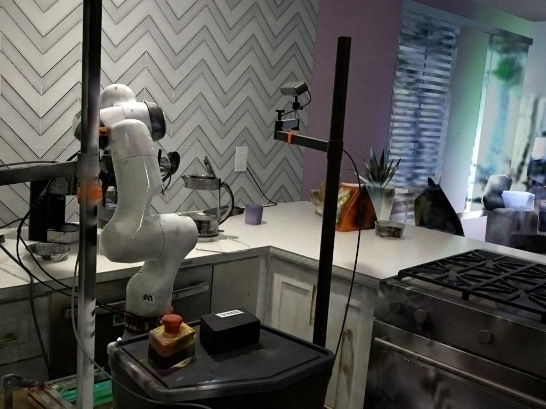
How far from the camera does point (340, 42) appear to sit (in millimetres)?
1395

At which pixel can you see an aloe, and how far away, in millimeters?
(376,190), 2968 millimeters

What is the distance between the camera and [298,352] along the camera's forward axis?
134.1cm

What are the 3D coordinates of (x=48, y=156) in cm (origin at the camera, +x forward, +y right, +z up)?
(234.7, -84.6, 18.0)

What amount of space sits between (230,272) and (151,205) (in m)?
0.638

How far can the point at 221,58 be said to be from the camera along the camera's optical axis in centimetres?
286.0

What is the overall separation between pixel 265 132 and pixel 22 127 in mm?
1253

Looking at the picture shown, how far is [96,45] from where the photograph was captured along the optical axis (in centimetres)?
108.7

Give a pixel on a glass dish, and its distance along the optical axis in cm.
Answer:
(387, 232), 265.5 cm

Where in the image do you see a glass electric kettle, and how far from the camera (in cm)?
(195,191), 229.6 cm

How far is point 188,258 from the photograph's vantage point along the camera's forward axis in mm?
2099

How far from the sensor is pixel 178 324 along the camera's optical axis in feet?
4.152

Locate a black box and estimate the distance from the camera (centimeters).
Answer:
[219,330], 129.3 centimeters

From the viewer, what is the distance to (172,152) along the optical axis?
2.359 m

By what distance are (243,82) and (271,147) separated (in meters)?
0.383

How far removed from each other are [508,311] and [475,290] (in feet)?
0.416

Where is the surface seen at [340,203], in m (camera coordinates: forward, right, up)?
(2.786, 0.304, 0.004)

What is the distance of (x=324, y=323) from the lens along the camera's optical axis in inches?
58.81

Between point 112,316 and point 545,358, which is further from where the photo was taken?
point 112,316

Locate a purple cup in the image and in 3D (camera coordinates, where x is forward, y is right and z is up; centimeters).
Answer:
(253, 215), at (270.5, -8.7, -5.0)

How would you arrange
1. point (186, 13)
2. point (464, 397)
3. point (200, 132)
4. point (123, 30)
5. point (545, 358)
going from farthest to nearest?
point (200, 132)
point (186, 13)
point (123, 30)
point (464, 397)
point (545, 358)

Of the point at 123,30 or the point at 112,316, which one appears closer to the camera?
the point at 112,316
